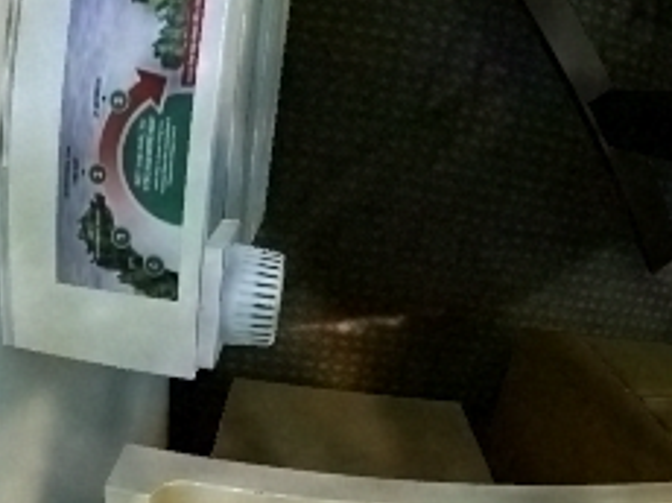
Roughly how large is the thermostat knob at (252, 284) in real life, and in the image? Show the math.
Real size ≈ 5.9 cm
Edge pixels: (244, 345), (258, 248)
Size in the image = √((258 − 244)² + (345 − 248)²) = 98 px
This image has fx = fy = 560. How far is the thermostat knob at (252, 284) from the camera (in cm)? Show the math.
Distance from the camera = focal length × real size / size in the image = 560 × 5.9 / 98 = 33.7 cm
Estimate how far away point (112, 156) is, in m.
0.292
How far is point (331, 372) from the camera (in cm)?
100.2
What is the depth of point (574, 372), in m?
0.729
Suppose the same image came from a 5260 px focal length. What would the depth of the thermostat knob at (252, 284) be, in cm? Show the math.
Distance from the camera = focal length × real size / size in the image = 5260 × 5.9 / 98 = 316.7 cm
